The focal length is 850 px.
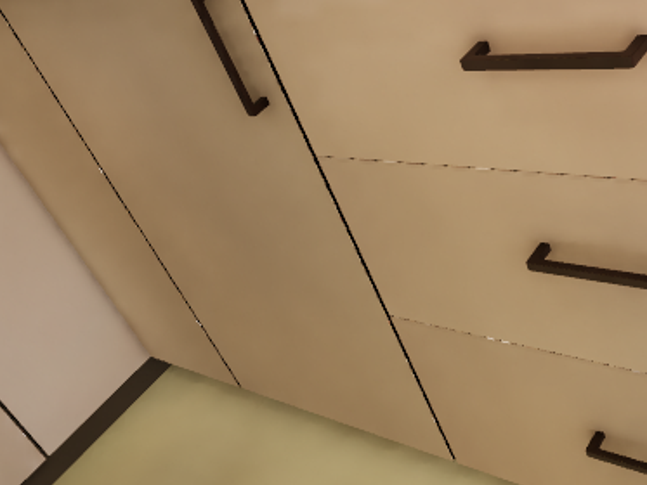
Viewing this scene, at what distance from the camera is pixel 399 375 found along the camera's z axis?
42.68 inches

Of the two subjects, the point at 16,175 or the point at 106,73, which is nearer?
the point at 106,73

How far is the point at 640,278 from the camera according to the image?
0.671m

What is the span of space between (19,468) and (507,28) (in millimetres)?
1201

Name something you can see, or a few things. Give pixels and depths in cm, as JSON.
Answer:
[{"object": "door", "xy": [63, 191], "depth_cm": 136.5}]

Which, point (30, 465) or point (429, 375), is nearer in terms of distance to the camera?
point (429, 375)

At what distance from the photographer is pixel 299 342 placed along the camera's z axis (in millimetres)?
1202

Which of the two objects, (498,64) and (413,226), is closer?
(498,64)

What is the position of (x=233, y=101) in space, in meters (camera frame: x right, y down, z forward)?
(-0.094, -0.149, 0.915)

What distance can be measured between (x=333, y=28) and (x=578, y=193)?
9.96 inches

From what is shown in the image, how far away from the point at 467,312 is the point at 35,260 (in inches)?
33.20

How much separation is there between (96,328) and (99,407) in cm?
16.0

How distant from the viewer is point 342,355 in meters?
1.148

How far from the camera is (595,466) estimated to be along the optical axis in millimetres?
941

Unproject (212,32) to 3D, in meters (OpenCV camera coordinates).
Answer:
(-0.103, -0.197, 0.816)

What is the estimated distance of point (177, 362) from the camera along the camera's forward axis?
5.160ft

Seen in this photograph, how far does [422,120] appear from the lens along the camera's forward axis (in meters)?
0.752

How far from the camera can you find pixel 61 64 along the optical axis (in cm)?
109.6
